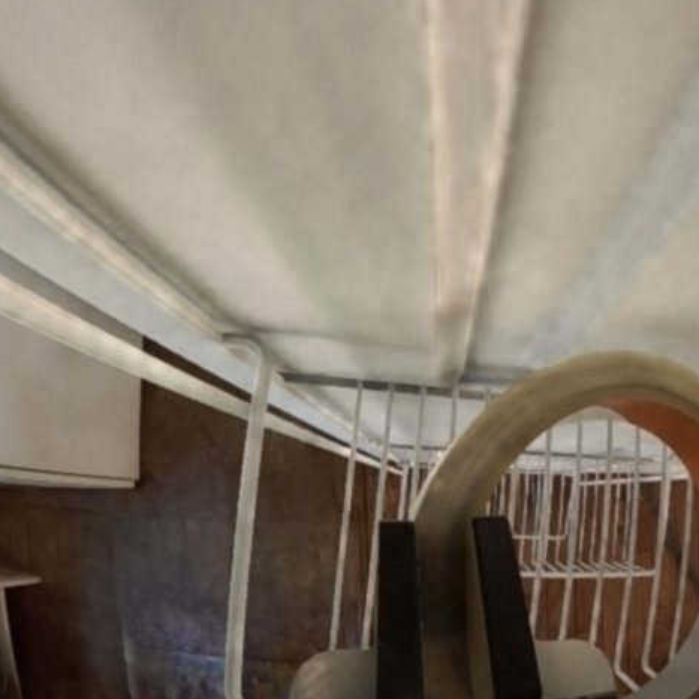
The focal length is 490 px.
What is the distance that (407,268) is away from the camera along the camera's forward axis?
0.099 m

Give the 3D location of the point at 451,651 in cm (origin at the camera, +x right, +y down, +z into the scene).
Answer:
(1.9, 5.8, 7.9)

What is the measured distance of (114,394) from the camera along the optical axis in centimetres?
97.7

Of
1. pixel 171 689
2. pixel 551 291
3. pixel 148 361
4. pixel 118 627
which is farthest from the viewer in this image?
pixel 118 627

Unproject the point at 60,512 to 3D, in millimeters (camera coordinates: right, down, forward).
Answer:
(-731, 396, 1029)

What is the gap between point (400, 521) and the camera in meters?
0.083

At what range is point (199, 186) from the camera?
7.6cm

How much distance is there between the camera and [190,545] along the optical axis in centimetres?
95.7

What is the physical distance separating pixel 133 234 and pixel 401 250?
0.056 metres

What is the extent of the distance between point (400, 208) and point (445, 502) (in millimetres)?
56

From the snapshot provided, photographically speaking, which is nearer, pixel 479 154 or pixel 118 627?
pixel 479 154

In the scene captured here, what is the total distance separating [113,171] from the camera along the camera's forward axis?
0.237 feet

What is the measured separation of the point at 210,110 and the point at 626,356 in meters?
0.101

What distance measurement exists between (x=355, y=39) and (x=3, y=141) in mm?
61

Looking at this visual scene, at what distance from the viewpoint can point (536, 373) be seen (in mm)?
102

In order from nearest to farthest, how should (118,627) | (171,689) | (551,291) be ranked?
1. (551,291)
2. (171,689)
3. (118,627)

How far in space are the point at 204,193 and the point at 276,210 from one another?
1.3cm

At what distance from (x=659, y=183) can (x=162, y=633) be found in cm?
116.9

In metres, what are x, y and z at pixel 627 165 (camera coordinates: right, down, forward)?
(0.045, -0.031, 0.067)

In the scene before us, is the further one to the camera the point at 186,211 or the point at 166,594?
the point at 166,594

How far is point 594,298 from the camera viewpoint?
11.2cm

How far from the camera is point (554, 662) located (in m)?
0.057

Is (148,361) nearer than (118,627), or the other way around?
(148,361)
